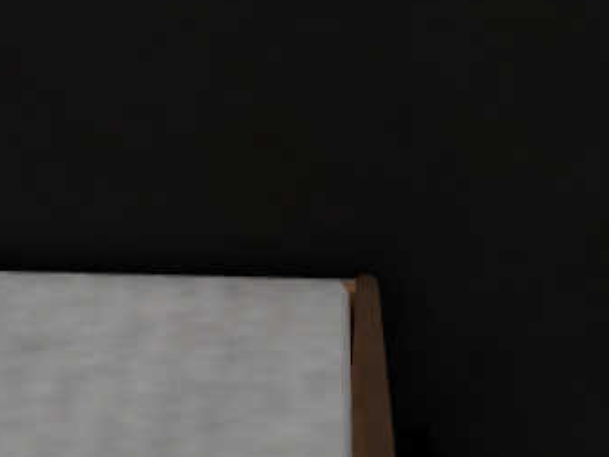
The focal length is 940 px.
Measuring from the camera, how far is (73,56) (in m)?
0.093

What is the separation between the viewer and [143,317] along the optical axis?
10.1cm

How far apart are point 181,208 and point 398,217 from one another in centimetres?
2.4

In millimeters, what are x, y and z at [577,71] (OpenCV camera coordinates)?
(27, -15, 92)

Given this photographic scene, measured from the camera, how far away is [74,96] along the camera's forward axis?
0.312 feet

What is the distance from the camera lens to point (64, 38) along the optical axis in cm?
9.1

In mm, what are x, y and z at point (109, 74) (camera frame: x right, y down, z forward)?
(-20, -15, 94)

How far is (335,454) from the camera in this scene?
0.087 metres

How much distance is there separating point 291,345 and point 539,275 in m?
0.030

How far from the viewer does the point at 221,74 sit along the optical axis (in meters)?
0.093

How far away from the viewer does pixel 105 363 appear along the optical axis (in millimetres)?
96

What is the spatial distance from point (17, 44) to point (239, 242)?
32 millimetres

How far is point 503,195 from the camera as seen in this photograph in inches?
3.98

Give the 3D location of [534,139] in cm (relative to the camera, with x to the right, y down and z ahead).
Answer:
(2.4, -0.9, 9.7)

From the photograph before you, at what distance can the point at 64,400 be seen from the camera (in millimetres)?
92

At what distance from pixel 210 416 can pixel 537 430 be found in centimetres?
5.1
